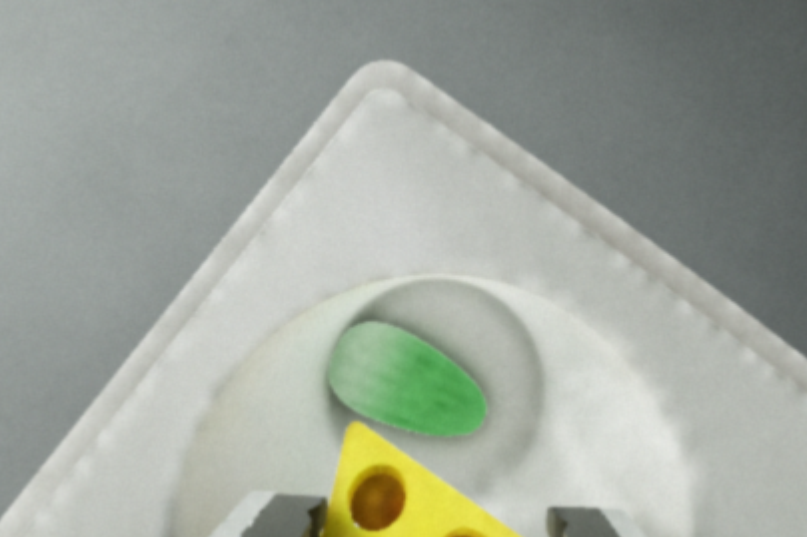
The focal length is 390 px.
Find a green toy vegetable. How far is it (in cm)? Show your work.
Position in the image: (392, 382)
Opposite edges: (335, 348), (483, 422)
Size in pixels = √((483 − 335)² + (422 − 348)²) = 165 px
True size ≈ 7.1 cm
Depth = focal length × true size ÷ size in pixels = 390 × 7.1 ÷ 165 = 16.8 cm
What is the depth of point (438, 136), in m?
0.081
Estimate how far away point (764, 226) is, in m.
0.214
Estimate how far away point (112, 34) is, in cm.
21.3
